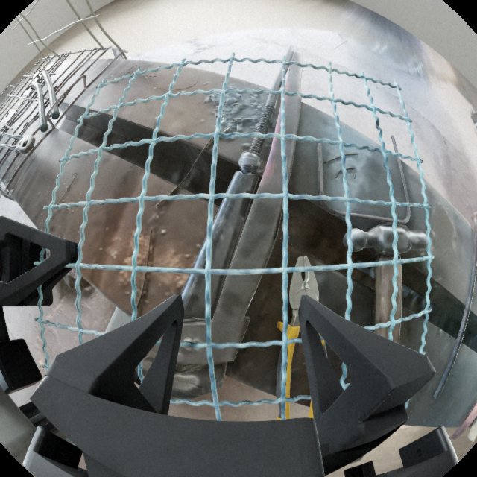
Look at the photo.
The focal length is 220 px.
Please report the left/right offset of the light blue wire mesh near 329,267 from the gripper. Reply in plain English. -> My estimate is 4.9 centimetres to the right.
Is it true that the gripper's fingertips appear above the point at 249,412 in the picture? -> Yes.
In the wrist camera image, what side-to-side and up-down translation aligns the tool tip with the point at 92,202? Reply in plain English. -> 9.4 centimetres to the left and 5.3 centimetres up in the end effector's frame.
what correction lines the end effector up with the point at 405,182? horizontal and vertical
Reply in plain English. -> Approximately 24.5 centimetres to the right and 5.2 centimetres up.
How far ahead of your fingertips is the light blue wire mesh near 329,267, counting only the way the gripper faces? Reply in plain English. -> 0.8 centimetres along the approach axis.
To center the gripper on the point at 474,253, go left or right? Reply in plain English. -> I'm going with right.
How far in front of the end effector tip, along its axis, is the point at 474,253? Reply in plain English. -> That'd be 10.8 centimetres.
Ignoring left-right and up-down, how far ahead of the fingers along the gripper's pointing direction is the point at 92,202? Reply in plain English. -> Around 2.4 centimetres to go.
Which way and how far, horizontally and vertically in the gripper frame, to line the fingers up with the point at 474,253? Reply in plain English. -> Aligning the claw with the point at 474,253 in the gripper's frame takes 43.3 centimetres to the right and 4.0 centimetres down.
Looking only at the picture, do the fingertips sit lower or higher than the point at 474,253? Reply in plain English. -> The fingertips are lower in the picture.
